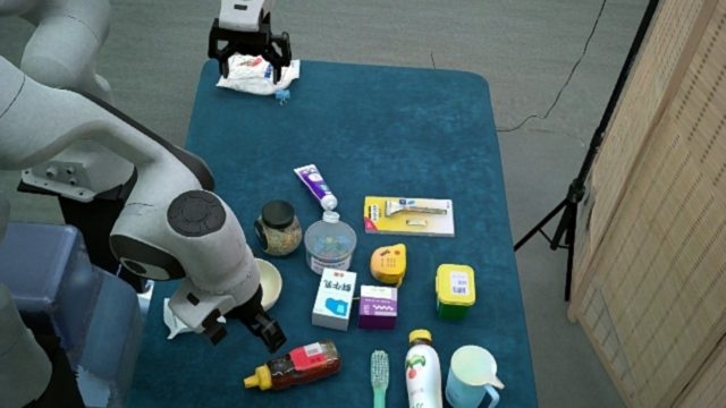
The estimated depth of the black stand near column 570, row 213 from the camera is two hundred thirty-five centimetres.
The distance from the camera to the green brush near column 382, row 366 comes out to one hundred forty-two centimetres.
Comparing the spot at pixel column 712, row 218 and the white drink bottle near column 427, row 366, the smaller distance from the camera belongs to the white drink bottle near column 427, row 366.
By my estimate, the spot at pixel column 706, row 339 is one hundred eighty-two centimetres from the camera.
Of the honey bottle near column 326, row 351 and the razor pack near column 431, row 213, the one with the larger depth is the razor pack.
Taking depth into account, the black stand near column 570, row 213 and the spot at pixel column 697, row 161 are sixty-two centimetres apart.
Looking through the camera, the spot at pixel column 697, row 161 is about one hundred seventy-five centimetres away.
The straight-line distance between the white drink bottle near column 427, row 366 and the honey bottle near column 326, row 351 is eighteen centimetres.
